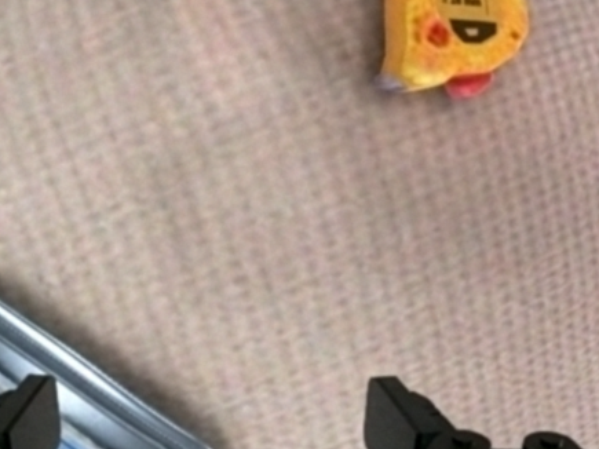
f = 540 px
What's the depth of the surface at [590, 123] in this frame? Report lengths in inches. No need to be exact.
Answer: 11
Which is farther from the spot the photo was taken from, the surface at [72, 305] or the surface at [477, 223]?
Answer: surface at [477, 223]
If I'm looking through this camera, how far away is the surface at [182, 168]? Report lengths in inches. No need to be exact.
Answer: 9
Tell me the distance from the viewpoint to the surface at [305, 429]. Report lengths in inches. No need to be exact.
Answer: 11
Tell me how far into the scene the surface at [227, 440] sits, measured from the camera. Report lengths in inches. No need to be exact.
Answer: 10
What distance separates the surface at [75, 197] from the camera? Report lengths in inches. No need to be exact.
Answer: 9
